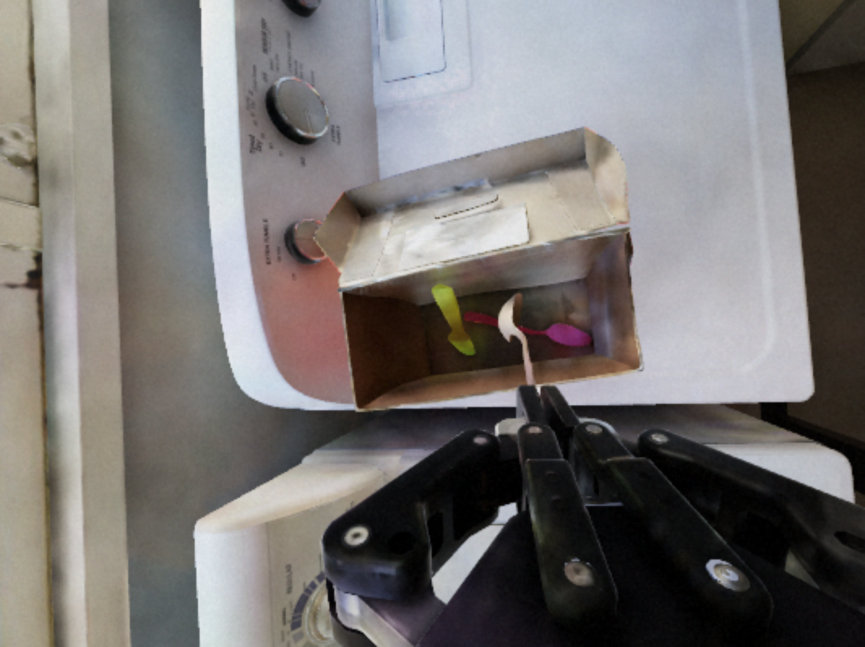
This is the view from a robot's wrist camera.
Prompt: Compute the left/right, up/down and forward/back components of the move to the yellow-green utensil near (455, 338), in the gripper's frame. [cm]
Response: 3.8 cm to the left, then 4.8 cm down, then 28.0 cm forward

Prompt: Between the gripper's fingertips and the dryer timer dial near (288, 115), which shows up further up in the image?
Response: the dryer timer dial near (288, 115)

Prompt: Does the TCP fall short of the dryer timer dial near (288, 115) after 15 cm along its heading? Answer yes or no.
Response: yes

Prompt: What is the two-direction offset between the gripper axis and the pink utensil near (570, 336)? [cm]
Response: 10.2 cm to the right, then 4.9 cm down

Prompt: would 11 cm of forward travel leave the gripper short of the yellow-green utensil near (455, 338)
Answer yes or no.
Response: yes

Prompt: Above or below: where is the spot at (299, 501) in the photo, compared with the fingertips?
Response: below

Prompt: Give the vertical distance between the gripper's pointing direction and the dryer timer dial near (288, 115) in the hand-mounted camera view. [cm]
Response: 20.0 cm up

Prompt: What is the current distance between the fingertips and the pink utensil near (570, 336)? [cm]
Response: 30.9 cm

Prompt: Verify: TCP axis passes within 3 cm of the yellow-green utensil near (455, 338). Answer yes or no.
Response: no

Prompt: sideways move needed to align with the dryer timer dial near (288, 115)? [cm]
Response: 22.3 cm to the left

